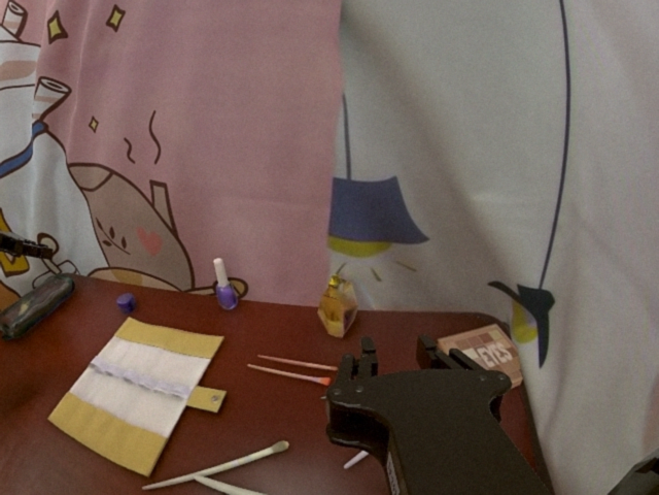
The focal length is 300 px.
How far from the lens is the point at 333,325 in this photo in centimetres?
39.6

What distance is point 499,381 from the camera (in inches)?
4.61

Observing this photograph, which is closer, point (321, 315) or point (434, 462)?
point (434, 462)

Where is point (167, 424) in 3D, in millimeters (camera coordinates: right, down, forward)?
(-179, 195, 259)

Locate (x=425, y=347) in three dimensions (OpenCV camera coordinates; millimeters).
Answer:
(59, 61, 171)

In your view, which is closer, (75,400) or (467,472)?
(467,472)

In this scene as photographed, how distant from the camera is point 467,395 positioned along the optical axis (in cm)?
11.0

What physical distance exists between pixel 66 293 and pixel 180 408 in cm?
43.0

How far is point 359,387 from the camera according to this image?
0.12 meters

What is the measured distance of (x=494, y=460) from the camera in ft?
0.23

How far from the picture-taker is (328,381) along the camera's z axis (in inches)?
12.94

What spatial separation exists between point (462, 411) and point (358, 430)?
0.156 ft

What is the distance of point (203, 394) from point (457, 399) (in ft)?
0.98

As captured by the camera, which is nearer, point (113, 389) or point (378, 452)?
point (378, 452)

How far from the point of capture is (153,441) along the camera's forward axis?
0.763ft

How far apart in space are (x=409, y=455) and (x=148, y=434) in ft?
0.99

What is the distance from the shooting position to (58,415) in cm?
22.6
